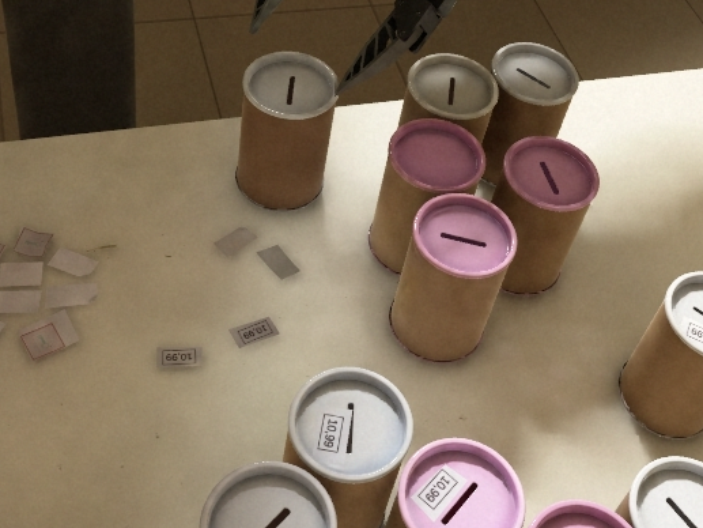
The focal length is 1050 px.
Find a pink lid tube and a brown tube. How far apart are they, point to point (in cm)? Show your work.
Pink lid tube: pixel (456, 309), depth ≈ 71.6 cm
Brown tube: pixel (271, 158), depth ≈ 79.4 cm
Difference across the image ≈ 17.0 cm
Depth difference = 79.4 − 71.6 = 7.8 cm
Straight-line distance = √(difference across the image² + depth difference²) = √(17.0² + 7.8²) = 18.7 cm
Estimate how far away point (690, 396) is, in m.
0.714
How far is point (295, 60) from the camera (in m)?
0.812
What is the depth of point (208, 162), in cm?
86.1
